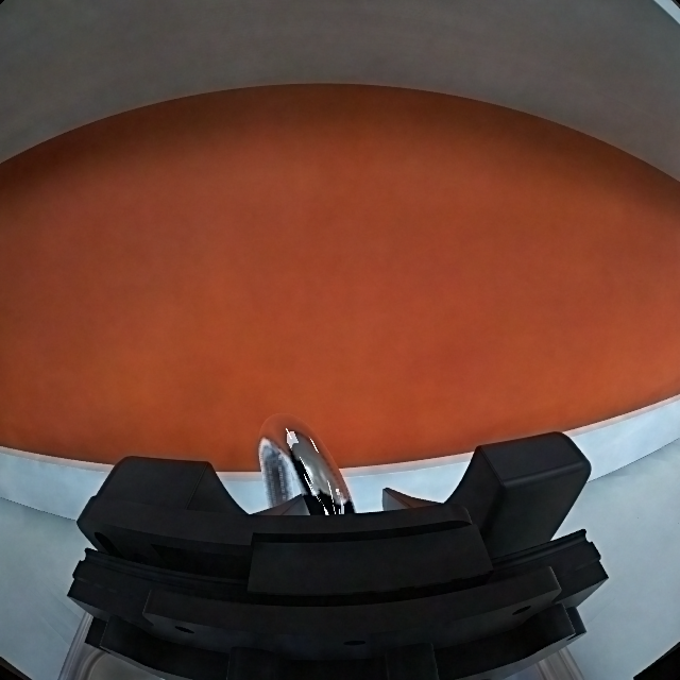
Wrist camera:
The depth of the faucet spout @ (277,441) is 148 mm.
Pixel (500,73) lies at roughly 181 mm from the camera.
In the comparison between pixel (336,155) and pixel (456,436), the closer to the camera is pixel (336,155).
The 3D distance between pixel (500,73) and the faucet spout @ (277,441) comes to 308 mm.
